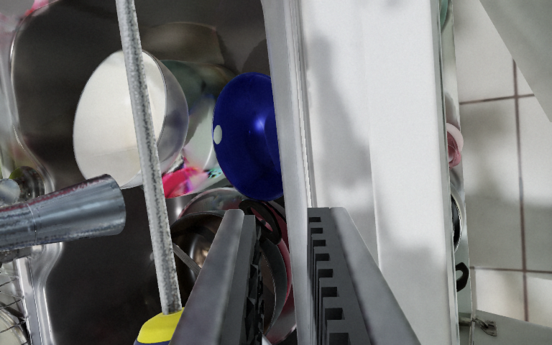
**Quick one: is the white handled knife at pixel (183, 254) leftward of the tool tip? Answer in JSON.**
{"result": true}

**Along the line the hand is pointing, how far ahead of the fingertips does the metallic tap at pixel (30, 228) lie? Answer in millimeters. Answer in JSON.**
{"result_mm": 150}

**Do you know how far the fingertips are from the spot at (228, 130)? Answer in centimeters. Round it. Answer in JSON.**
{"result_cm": 38}

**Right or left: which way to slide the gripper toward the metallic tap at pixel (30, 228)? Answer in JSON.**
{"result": "left"}

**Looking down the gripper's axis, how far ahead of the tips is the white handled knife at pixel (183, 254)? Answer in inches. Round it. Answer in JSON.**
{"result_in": 13}

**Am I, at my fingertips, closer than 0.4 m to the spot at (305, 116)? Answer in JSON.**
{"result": true}

